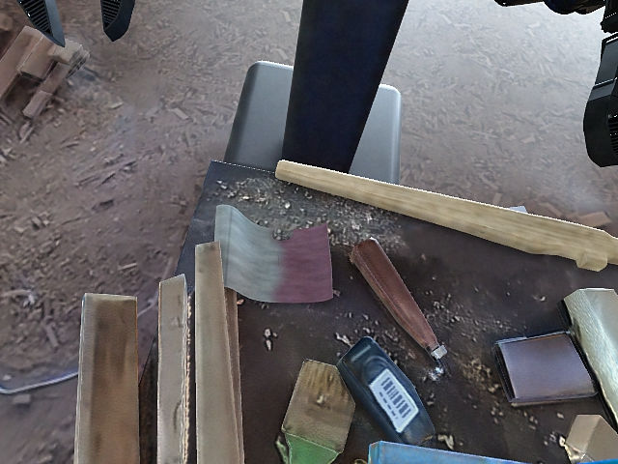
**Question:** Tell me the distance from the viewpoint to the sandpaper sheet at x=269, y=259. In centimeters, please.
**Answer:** About 53.0 cm.

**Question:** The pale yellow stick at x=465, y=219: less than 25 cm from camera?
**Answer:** nope

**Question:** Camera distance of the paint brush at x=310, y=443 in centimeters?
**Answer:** Looks like 44.0 cm.

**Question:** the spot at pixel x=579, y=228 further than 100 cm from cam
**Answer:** nope

